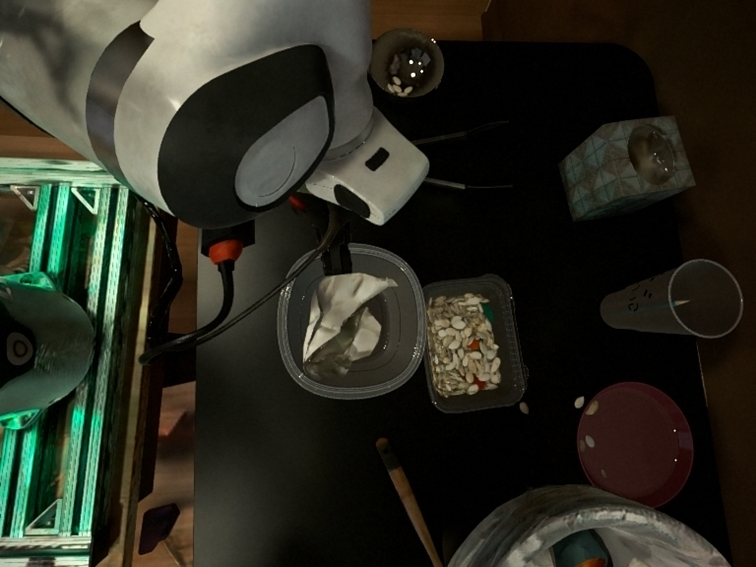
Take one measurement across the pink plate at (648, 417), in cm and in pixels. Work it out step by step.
Real size: about 17.7 cm
Opposite edges: (580, 418), (691, 463)
Size in pixels = sqrt((691 - 580)^2 + (463 - 418)^2) = 120 px
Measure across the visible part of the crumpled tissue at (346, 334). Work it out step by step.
Real size: about 12.6 cm
Opposite edges: (340, 375), (357, 272)
Size in pixels = sqrt((357 - 340)^2 + (375 - 272)^2) = 104 px
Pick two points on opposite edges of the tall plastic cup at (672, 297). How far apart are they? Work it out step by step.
Real size: about 8.9 cm
Opposite edges: (669, 333), (675, 268)
Size in pixels = sqrt((675 - 669)^2 + (333 - 268)^2) = 65 px
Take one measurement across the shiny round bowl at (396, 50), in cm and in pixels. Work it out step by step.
Real size: about 12.7 cm
Opposite edges: (406, 28), (406, 105)
Size in pixels = 105 - 28 = 77 px
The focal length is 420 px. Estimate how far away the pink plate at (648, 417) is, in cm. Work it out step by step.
Distance from the camera = focal length * real size / size in pixels = 420 * 17.7 / 120 = 62.0 cm
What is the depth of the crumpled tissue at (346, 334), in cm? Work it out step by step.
Distance from the camera = focal length * real size / size in pixels = 420 * 12.6 / 104 = 50.9 cm
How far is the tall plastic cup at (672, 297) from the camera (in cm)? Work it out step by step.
Distance from the camera = focal length * real size / size in pixels = 420 * 8.9 / 65 = 57.5 cm
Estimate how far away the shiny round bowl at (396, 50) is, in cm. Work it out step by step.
Distance from the camera = focal length * real size / size in pixels = 420 * 12.7 / 77 = 69.3 cm
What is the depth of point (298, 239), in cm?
66.4
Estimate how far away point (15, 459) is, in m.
0.506
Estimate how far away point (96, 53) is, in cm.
18.4
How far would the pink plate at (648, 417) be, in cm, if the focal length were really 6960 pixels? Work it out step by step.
Distance from the camera = focal length * real size / size in pixels = 6960 * 17.7 / 120 = 1026.6 cm
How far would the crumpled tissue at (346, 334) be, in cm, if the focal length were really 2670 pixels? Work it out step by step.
Distance from the camera = focal length * real size / size in pixels = 2670 * 12.6 / 104 = 323.5 cm
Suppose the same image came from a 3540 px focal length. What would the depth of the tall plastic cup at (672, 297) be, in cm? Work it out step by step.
Distance from the camera = focal length * real size / size in pixels = 3540 * 8.9 / 65 = 484.7 cm
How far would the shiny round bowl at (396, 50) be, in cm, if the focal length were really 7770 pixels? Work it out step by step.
Distance from the camera = focal length * real size / size in pixels = 7770 * 12.7 / 77 = 1281.5 cm
